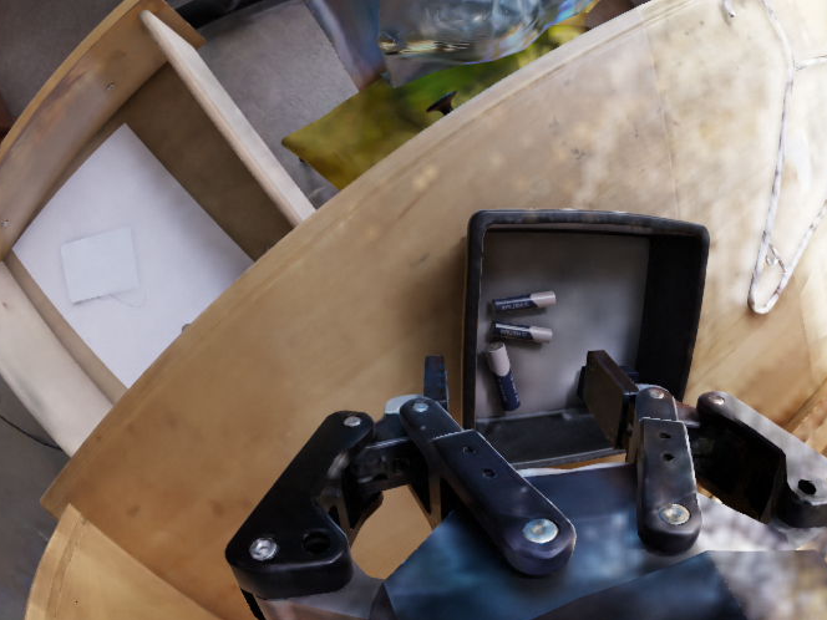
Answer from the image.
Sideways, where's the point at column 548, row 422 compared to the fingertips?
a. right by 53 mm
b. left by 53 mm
a
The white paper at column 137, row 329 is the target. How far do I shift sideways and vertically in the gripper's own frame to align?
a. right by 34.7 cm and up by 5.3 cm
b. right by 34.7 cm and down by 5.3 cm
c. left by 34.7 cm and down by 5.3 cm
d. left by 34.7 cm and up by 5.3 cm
c
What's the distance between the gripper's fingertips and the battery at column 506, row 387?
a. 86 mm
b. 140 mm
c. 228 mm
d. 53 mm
b
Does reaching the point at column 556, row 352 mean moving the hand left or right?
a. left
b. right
b
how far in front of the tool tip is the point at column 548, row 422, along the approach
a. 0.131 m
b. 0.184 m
a
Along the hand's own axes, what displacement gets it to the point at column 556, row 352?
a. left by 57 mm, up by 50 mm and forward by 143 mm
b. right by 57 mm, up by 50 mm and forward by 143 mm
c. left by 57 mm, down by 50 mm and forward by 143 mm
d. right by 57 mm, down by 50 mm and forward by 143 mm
d
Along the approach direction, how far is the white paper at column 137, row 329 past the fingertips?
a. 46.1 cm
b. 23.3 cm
b
